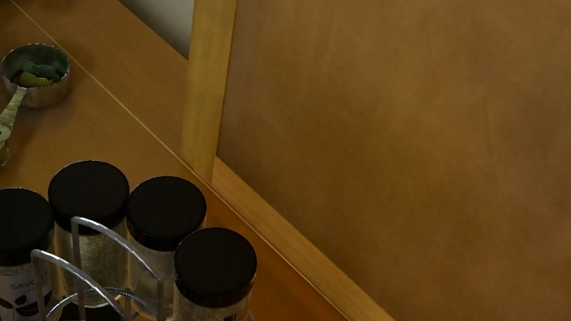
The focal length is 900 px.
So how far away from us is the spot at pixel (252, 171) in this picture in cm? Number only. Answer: 75.4
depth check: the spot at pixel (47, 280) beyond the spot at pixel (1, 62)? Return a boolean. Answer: false
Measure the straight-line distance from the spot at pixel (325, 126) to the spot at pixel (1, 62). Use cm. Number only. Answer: 35.9
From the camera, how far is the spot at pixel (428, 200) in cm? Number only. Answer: 60.4
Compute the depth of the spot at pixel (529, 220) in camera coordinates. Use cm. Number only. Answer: 54.4
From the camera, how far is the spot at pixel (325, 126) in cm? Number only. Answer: 65.3
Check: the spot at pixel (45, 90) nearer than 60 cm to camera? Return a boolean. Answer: false
